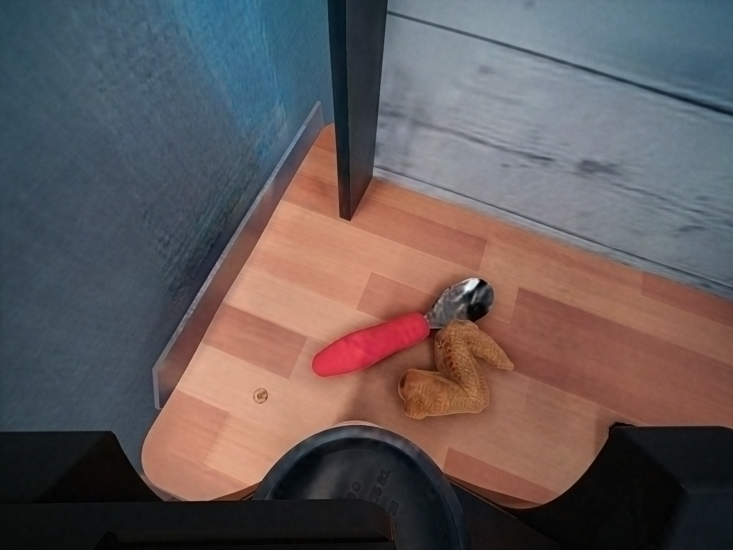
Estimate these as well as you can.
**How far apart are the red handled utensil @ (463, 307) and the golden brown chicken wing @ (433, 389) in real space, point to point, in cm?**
I'd say 6.7 centimetres.

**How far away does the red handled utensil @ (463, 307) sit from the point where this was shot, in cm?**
21.9 centimetres, roughly.

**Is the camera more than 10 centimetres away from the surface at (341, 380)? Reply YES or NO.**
YES

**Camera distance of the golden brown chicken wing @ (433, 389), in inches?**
The camera is 7.0 inches from the golden brown chicken wing @ (433, 389).

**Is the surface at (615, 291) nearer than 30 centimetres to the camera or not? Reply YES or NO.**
YES

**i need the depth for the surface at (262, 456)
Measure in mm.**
The camera is 184 millimetres from the surface at (262, 456).

